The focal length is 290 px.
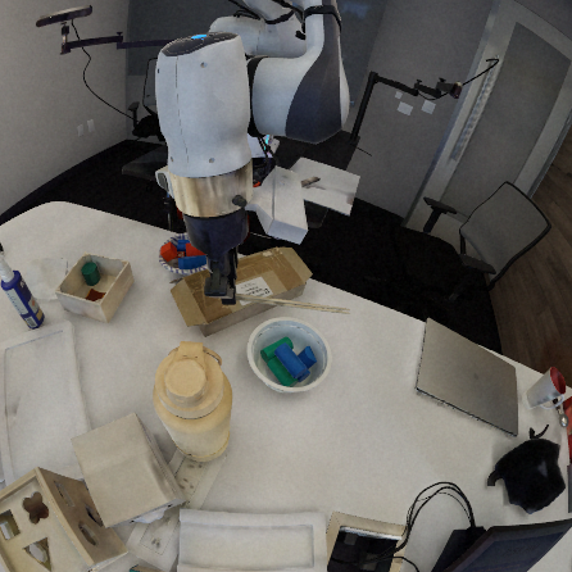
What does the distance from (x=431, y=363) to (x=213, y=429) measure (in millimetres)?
532

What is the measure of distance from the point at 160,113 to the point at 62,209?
85.5 centimetres

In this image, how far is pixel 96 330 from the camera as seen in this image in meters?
0.512

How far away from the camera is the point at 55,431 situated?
0.345 meters

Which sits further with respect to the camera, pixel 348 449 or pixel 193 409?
pixel 348 449

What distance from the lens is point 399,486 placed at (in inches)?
16.27

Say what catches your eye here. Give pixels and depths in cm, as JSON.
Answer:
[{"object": "chair", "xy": [439, 273], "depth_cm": 134.3}, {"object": "silver laptop", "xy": [453, 371], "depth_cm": 59.8}, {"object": "wooden shape sorter cube", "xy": [53, 521], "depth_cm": 17.9}, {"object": "white bowl", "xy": [267, 330], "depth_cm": 54.5}, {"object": "touch panel", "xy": [471, 559], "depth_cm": 21.7}, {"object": "tissue box", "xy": [127, 468], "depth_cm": 27.3}]

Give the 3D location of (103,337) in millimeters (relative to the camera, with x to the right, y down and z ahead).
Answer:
(-372, 101, 504)

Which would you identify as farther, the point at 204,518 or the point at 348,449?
the point at 348,449

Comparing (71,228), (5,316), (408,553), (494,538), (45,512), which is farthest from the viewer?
(71,228)

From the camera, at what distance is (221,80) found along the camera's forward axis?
18.9 cm

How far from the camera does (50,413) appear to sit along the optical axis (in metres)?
0.363

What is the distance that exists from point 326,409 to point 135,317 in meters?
0.431

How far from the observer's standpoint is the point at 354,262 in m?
2.076

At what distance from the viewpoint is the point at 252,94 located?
0.825ft

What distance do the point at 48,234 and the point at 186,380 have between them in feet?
2.660

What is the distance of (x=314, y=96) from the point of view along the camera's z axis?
23.9 cm

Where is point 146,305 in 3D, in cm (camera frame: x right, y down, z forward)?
(-30.2, 4.1, 58.2)
